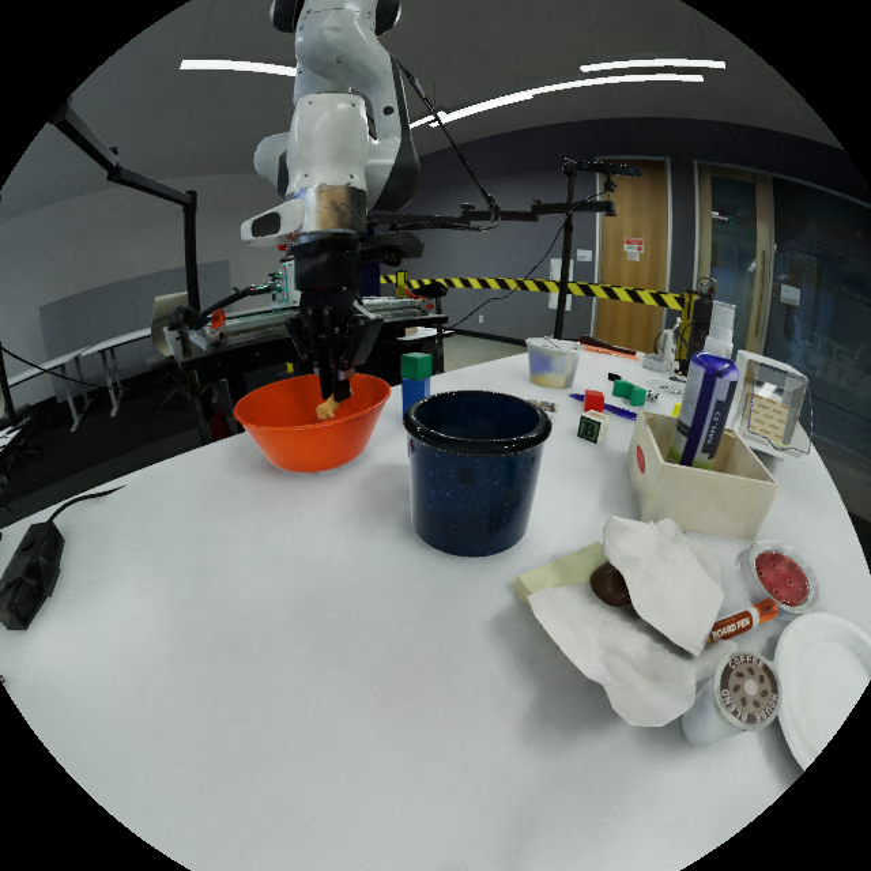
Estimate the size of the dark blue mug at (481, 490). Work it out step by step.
Real span ≈ 13.0 cm
Endpoints: (475, 390), (485, 556)
Span in pixels = √((485 - 475)² + (556 - 390)²) = 166 px
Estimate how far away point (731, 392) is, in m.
0.226
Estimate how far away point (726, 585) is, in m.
0.182
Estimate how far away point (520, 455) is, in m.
0.204
